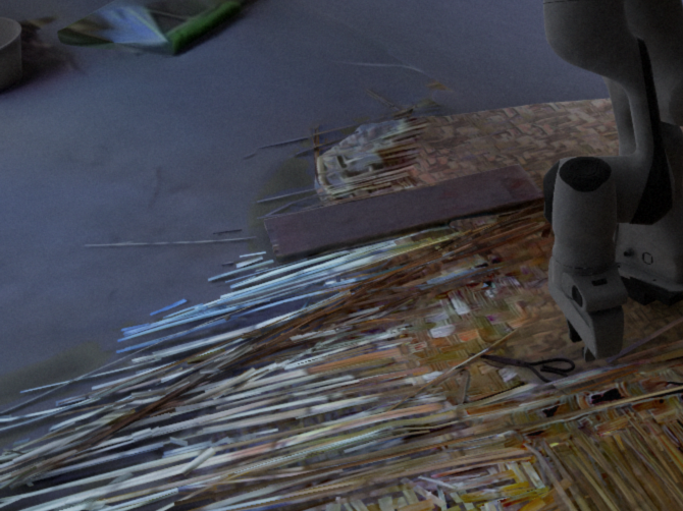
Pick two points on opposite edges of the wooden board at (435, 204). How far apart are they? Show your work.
Actual span ≈ 56.5 cm
Edge pixels: (270, 241), (534, 183)
Span in pixels = √((534 − 270)² + (241 − 183)²) = 270 px
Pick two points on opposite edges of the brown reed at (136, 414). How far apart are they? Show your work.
Actual span ≈ 25.6 cm
Edge pixels: (75, 449), (210, 373)
Span in pixels = √((210 − 75)² + (449 − 373)²) = 155 px
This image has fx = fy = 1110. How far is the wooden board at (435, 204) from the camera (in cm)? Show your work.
Depth = focal length × actual span / span in pixels = 1110 × 56.5 / 270 = 232.3 cm
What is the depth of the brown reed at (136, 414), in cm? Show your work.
Depth = focal length × actual span / span in pixels = 1110 × 25.6 / 155 = 183.3 cm
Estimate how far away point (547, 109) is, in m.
2.686
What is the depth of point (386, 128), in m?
2.673
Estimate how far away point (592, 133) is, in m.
2.556
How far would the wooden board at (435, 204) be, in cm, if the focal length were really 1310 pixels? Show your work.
Depth = focal length × actual span / span in pixels = 1310 × 56.5 / 270 = 274.1 cm
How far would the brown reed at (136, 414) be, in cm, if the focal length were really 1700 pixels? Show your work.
Depth = focal length × actual span / span in pixels = 1700 × 25.6 / 155 = 280.8 cm
